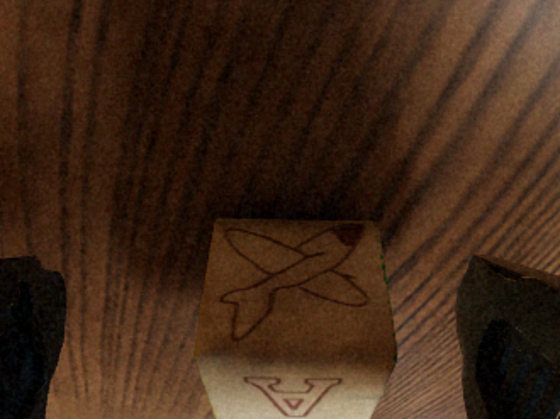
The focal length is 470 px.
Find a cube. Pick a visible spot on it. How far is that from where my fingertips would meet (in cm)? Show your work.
Where the fingertips would meet: at (256, 297), depth ≈ 7.7 cm
Cube: at (268, 358), depth ≈ 6.4 cm
Ahead = object depth − fingertip depth = 6.4 − 7.7 = -1.3 cm
Right of the fingertips ≈ 0.2 cm
Down from the fingertips ≈ 0.6 cm
Distance = √(ahead² + right² + down²) = √((-1.3)² + 0.2² + 0.6²) = 1.4 cm
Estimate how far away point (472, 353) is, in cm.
6.5
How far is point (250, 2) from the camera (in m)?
0.06
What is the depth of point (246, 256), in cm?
7.9
